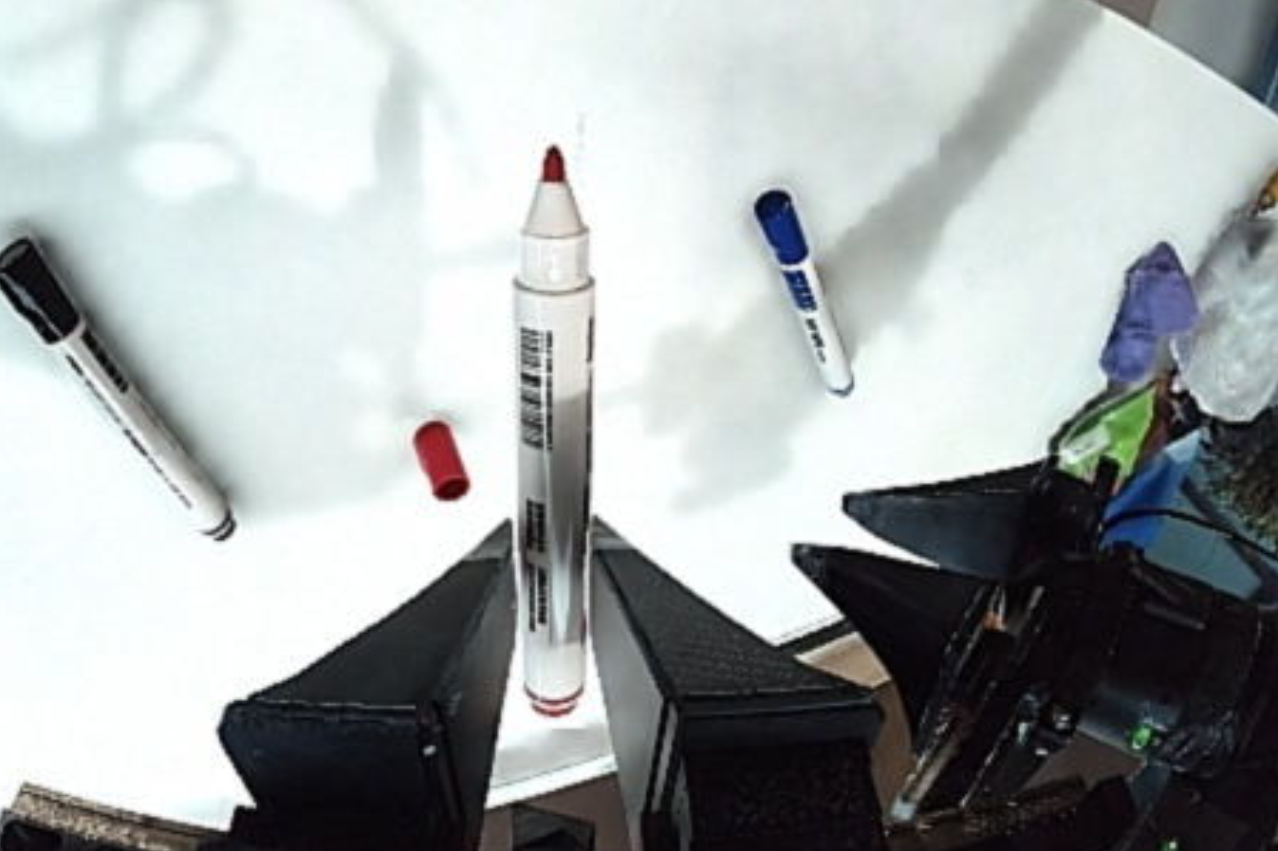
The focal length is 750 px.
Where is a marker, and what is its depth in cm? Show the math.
Pixel: (562, 508)
Opposite edges: (515, 414), (591, 414)
Size in the image = 591 − 515 = 76 px
Actual size ≈ 1.4 cm
Distance = focal length × actual size ÷ size in the image = 750 × 1.4 ÷ 76 = 13.8 cm
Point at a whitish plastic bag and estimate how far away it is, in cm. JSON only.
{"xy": [1268, 325], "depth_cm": 46.2}
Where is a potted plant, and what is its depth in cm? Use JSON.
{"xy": [1256, 488], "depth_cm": 57.4}
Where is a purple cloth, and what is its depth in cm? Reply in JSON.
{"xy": [1165, 277], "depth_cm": 46.6}
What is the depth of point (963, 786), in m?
0.149
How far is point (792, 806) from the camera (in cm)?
7.3
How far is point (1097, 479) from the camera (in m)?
0.237
